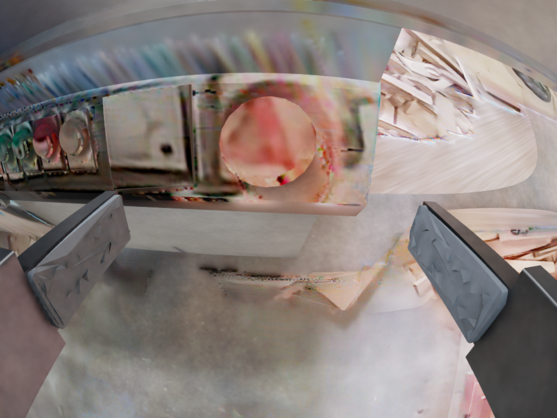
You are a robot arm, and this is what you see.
Query: depth from camera for the emergency stop button near (272, 132)
Report lengths in mm.
Result: 133 mm
Query: Distance, the push button near (76, 144) to the emergency stop button near (272, 132) in mm?
Result: 148 mm
Query: Guess how far the push button near (76, 144) is from the lens. Report lengths in mm.
Result: 152 mm
